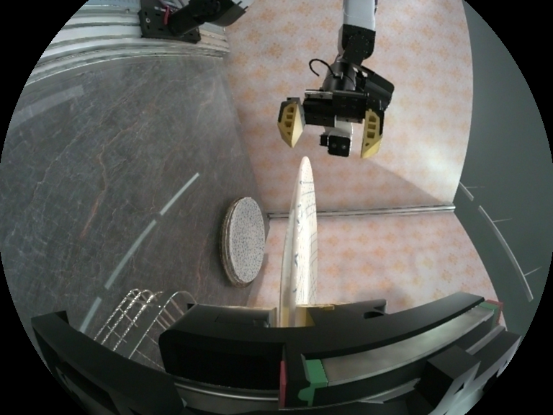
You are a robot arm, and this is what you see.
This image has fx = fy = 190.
How far away from the viewer does the large grid patterned plate at (299,268) sit?
Roughly 0.157 m
Of the two, the spot at (430,277) and the metal wire dish rack at (160,302), which is closest to the camera?
The metal wire dish rack at (160,302)
is the spot at (250,151) behind the spot at (233,228) depth-wise
Reply YES or NO.
YES
